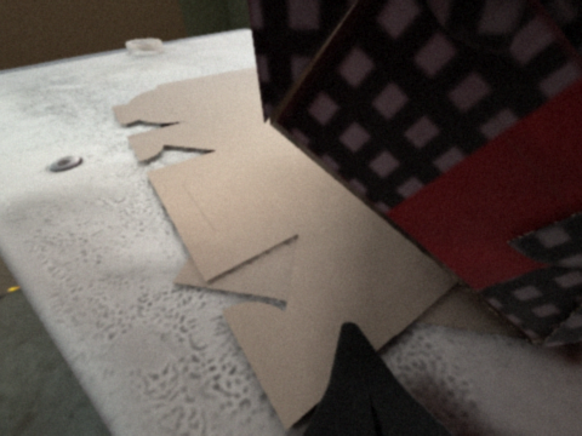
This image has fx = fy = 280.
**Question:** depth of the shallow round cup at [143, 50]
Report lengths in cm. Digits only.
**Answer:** 54.8

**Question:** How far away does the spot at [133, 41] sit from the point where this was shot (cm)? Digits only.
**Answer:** 57.2

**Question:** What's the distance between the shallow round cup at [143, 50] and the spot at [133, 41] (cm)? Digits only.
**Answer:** 4.8

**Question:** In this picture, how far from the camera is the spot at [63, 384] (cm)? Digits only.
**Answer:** 96.1

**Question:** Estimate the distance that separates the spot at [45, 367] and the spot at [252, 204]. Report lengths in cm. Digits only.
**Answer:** 122.6

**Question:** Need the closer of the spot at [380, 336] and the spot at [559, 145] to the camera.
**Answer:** spot at [559, 145]

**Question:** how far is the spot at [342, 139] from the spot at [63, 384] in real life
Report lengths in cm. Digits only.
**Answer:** 126.3

